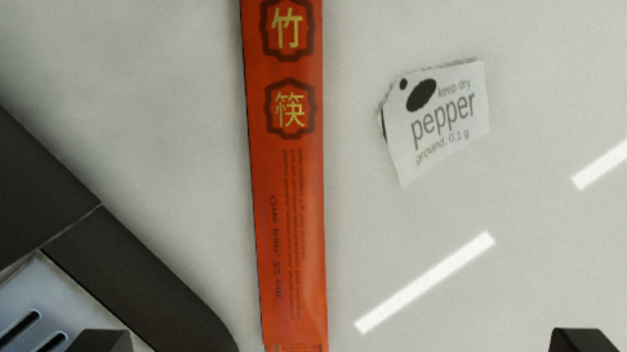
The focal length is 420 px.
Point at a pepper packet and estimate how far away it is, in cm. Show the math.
Position in the image: (454, 111)
Edge pixels: (383, 134), (488, 115)
Apparent span = √((488 - 383)² + (134 - 115)²) = 107 px
True span ≈ 3.9 cm
Depth = focal length × true span / apparent span = 420 × 3.9 / 107 = 15.3 cm
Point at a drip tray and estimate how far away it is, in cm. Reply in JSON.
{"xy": [87, 262], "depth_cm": 14.0}
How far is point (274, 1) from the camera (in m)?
0.135
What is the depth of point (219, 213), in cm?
16.8
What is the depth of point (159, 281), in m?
0.163
